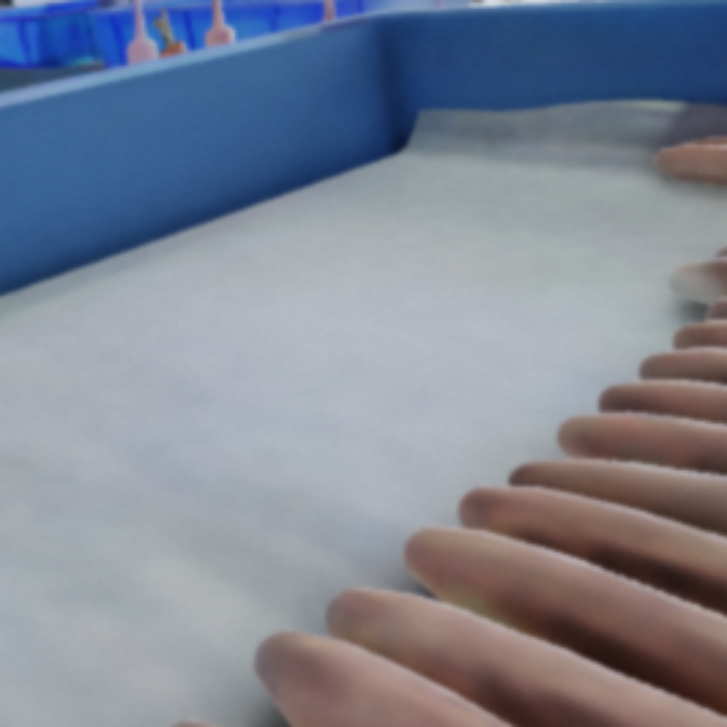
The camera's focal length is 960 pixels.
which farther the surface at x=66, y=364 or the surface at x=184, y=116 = the surface at x=184, y=116
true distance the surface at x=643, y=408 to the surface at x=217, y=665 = 9.5 centimeters
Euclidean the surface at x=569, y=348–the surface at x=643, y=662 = 12.4 centimeters
